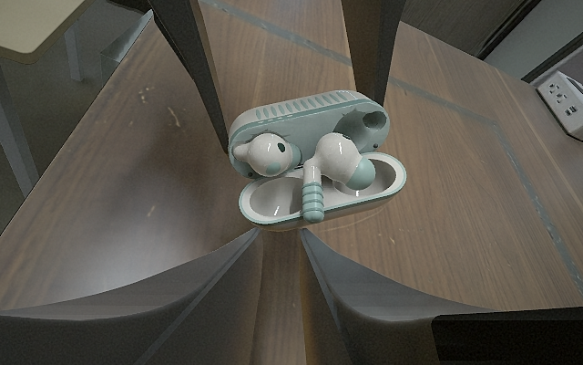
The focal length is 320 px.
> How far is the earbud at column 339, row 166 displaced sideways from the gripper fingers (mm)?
19 mm to the right.
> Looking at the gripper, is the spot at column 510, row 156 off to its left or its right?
Right.
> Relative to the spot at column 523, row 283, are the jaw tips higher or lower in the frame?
Higher.
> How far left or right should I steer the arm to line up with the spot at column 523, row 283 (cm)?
21.3 cm to the right.
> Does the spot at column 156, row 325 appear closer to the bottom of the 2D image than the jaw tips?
Yes.
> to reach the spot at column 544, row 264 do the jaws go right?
Yes.
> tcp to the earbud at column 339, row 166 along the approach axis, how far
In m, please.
0.011 m.
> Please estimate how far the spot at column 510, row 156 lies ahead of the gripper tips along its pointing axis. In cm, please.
27.0 cm.
